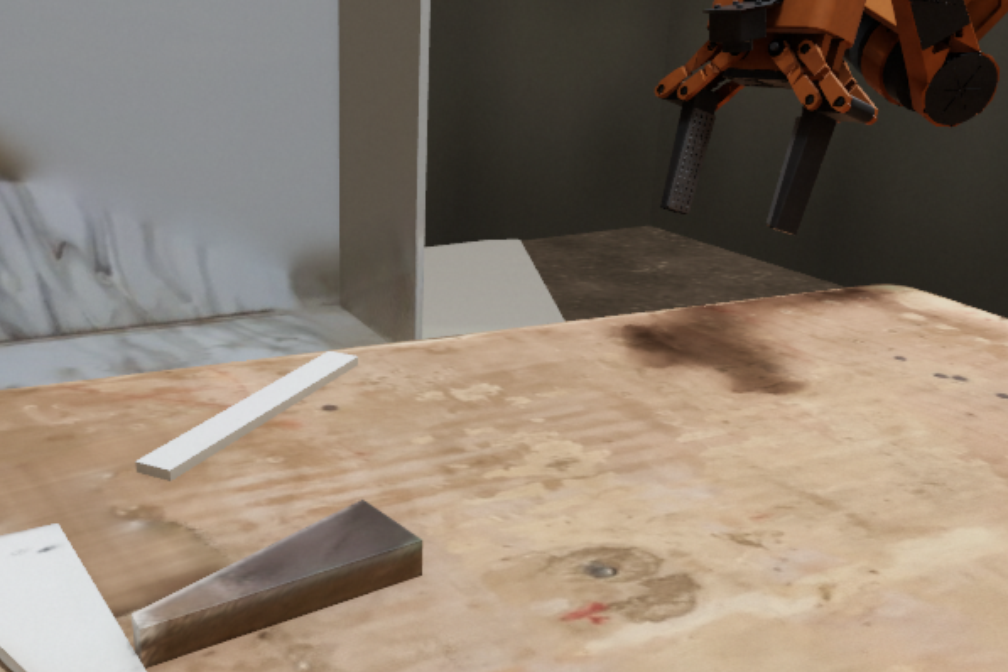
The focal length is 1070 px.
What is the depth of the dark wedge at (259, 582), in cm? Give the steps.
Real size: about 11.9 cm
Edge pixels: (133, 626), (410, 531)
Apparent size = sqrt((410 - 133)^2 + (626 - 531)^2) = 293 px
Depth = focal length * real size / apparent size = 1070 * 11.9 / 293 = 43.5 cm
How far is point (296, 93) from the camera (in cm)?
213.9
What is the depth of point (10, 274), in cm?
202.4
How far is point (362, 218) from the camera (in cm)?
214.5
